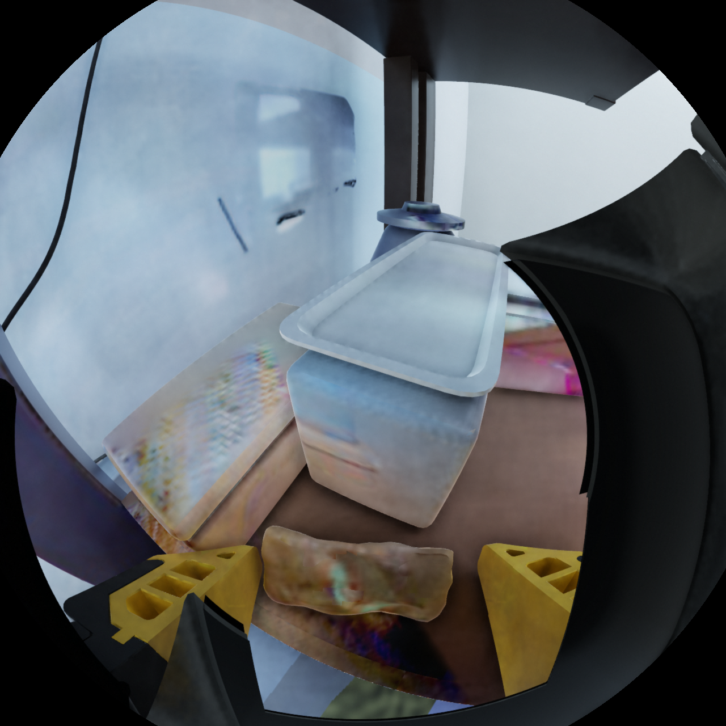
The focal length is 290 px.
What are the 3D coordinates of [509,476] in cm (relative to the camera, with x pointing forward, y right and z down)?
(12.0, 7.1, 5.5)

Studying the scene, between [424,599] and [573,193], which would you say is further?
[573,193]

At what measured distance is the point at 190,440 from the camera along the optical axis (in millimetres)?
86

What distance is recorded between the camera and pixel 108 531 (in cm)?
9.2

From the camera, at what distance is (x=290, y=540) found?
79 millimetres

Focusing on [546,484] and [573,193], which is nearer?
[546,484]

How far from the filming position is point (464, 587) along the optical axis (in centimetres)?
8.2

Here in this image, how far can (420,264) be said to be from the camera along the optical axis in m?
0.15

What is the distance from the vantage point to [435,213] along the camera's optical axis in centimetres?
23.8

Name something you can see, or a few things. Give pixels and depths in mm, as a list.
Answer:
- small tea pouch [331,566]: 77 mm
- rectangular tray-like lid [455,285]: 128 mm

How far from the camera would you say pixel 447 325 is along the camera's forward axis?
9.7 centimetres

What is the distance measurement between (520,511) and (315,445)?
0.10 meters

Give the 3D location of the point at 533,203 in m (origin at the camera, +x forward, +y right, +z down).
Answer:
(1.313, 1.011, -0.947)

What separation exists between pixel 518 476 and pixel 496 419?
0.04 metres

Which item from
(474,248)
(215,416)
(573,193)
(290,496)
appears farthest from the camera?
(573,193)

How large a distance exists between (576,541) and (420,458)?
0.324 ft

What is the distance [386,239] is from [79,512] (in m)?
0.31

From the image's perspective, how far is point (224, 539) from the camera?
0.08 meters
